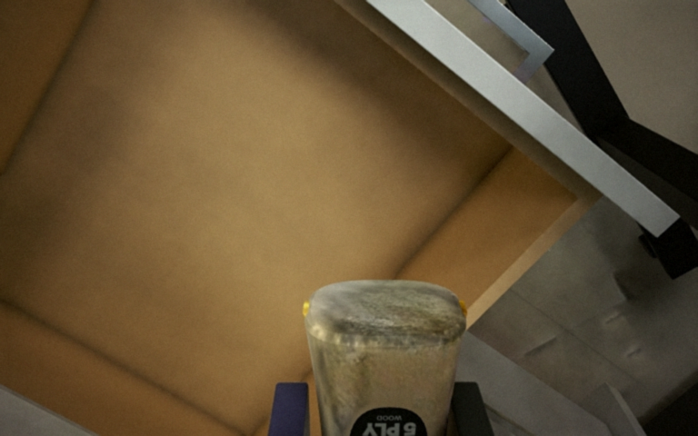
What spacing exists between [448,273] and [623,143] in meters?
0.497

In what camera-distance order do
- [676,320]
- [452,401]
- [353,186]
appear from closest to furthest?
[452,401] < [353,186] < [676,320]

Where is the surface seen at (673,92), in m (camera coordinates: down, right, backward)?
(-0.219, 0.564, -0.968)

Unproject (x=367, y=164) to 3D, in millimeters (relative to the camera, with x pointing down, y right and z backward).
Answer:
(-50, 18, -522)

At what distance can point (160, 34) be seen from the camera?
477 mm

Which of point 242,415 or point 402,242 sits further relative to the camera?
point 242,415

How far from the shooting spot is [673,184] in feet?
2.222

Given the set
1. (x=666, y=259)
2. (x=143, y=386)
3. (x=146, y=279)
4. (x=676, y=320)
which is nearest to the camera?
(x=146, y=279)

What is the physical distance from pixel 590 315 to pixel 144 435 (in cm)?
91.9

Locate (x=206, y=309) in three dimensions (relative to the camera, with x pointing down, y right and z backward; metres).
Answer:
(0.097, -0.151, -0.589)

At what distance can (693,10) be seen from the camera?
0.914m

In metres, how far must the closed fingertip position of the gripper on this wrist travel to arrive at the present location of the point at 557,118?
0.249

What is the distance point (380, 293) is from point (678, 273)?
3.524 feet

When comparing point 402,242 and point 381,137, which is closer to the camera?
point 381,137

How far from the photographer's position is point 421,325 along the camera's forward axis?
0.108 metres

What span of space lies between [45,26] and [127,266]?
246 mm

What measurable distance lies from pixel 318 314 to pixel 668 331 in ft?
4.171

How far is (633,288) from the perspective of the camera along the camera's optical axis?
44.32 inches

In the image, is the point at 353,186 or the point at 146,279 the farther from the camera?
the point at 146,279

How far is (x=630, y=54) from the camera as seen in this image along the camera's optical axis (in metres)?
0.943

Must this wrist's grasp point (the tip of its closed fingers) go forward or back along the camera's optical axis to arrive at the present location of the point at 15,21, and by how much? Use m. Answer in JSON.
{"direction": "forward", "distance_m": 0.240}

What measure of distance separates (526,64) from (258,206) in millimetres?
280

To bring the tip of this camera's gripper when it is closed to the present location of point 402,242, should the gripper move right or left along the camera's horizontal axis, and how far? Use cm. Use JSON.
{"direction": "right", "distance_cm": 4.7}

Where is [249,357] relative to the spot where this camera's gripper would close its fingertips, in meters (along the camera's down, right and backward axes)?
(0.108, -0.116, -0.483)

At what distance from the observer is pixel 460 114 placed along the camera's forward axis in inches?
19.78

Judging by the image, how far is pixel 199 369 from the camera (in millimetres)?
620

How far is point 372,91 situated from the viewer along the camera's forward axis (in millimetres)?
495
